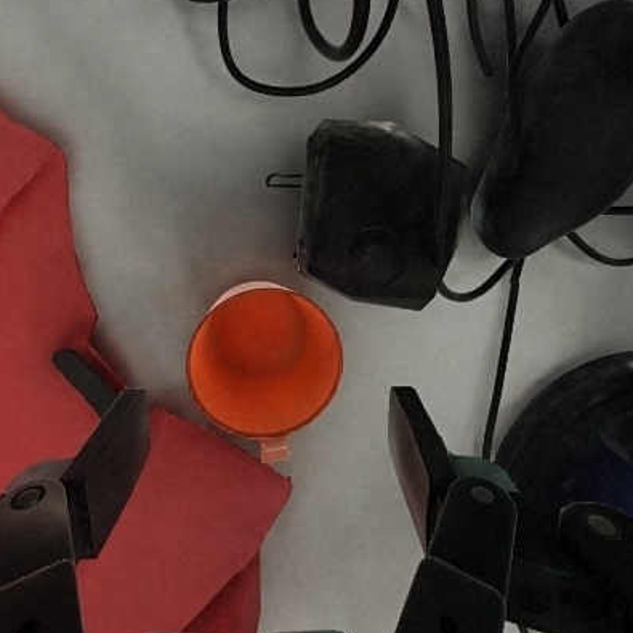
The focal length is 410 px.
Q: does the small black box located at [366, 252] exceed 30 cm in distance from the camera
Return a boolean.
A: false
Q: Ranking point [548, 237] and point [539, 612] by distance from the camera, which comes out farther?
A: point [548, 237]
Q: Say the depth of the orange toy cup located at [257, 356].
A: 19.4 cm
Q: How far off is point [255, 204] from whoever took this picture?
A: 17.4 cm
Q: does point [276, 108] exceed 40 cm in distance from the camera
Return a boolean.
A: false
